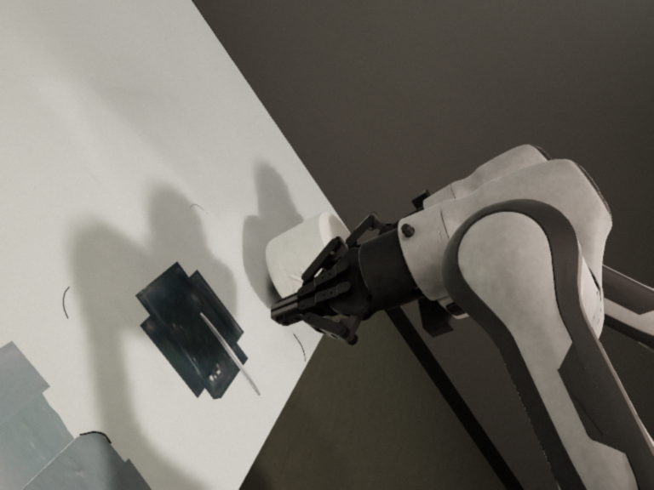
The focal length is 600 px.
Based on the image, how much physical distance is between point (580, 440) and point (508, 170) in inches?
18.46

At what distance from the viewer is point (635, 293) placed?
687 millimetres

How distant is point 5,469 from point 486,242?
406mm

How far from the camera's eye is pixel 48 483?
48.7 cm

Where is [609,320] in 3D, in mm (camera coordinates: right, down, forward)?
(331, 88, 699)

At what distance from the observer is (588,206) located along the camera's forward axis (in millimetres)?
505

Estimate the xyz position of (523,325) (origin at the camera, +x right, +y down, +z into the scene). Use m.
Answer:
(0.132, 0.054, 0.402)

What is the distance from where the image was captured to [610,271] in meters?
0.69

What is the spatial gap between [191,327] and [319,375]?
1.78m

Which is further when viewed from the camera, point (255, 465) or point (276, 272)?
point (255, 465)

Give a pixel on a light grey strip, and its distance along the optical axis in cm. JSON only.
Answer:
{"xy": [229, 349], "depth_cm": 77.5}

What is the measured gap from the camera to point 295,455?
2043mm

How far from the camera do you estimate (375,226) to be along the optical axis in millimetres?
875

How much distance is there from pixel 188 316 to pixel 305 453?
1503 millimetres

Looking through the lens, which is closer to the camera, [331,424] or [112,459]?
[112,459]

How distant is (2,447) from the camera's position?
47.1 cm

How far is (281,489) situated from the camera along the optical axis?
74.59 inches

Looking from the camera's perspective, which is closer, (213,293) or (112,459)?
(112,459)
